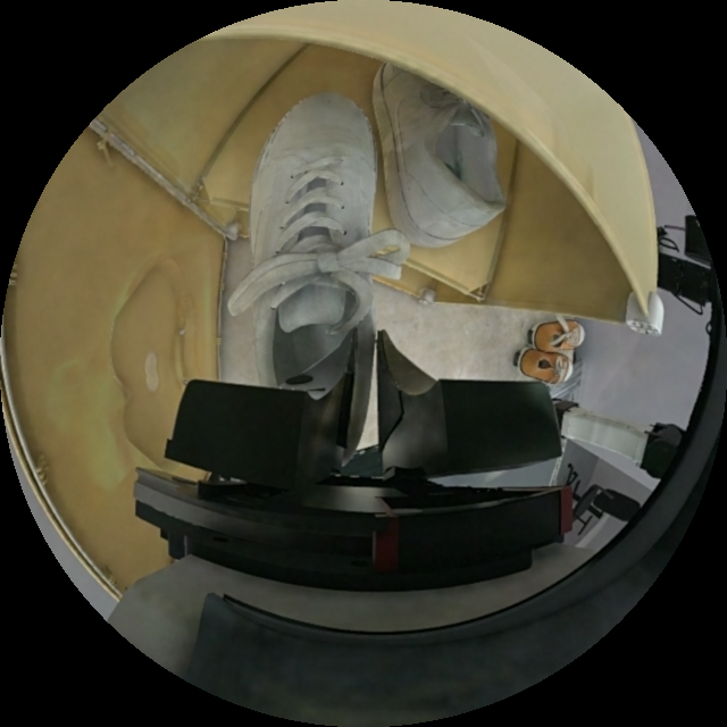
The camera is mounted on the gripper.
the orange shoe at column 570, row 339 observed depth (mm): 470
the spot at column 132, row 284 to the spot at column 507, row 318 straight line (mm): 597
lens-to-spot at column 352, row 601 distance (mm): 18
